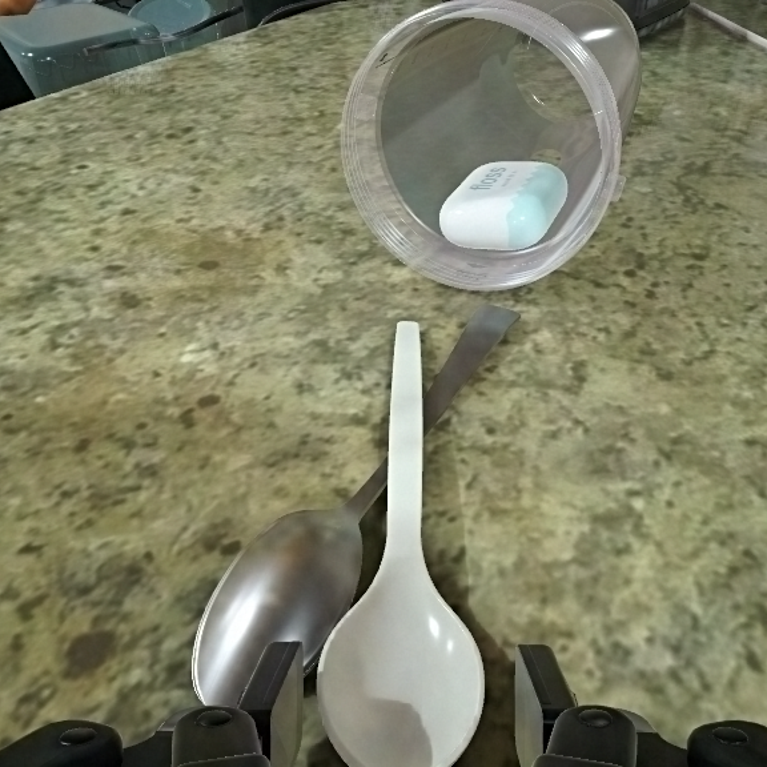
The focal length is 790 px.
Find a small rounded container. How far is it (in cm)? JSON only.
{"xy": [514, 208], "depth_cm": 30.0}
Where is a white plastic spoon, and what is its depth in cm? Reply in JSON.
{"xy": [396, 683], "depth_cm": 17.8}
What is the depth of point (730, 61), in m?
0.54
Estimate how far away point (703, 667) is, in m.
0.18
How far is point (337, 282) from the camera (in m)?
0.31
